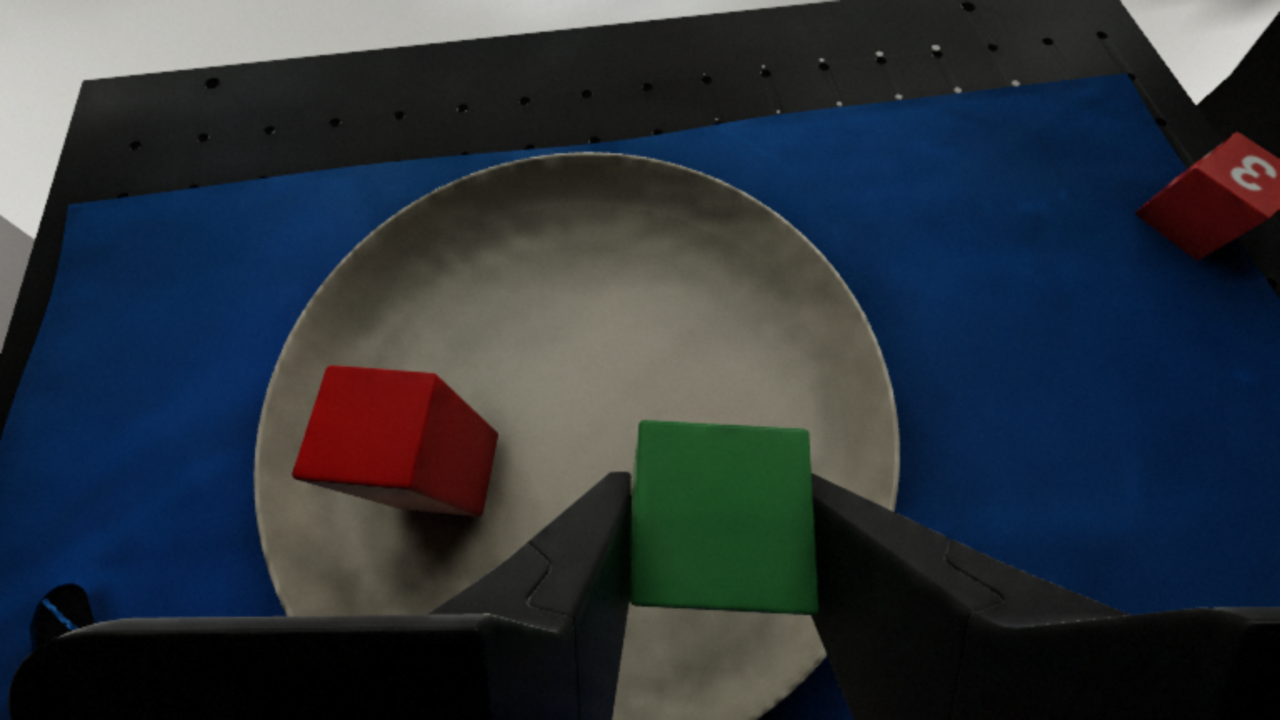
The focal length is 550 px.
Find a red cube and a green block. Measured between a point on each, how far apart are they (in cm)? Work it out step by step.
Red cube: at (1249, 197), depth ≈ 20.4 cm
Green block: at (749, 524), depth ≈ 8.6 cm
Gap in the image plane ≈ 22.5 cm
Depth gap = 20.4 - 8.6 = 11.8 cm
Total distance = √(gap in the image plane² + depth gap²) = √(22.5² + 11.8²) = 25.4 cm
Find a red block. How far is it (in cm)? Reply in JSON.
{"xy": [427, 467], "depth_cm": 13.7}
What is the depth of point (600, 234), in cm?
22.3
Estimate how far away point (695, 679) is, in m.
0.161
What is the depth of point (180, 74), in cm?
26.5
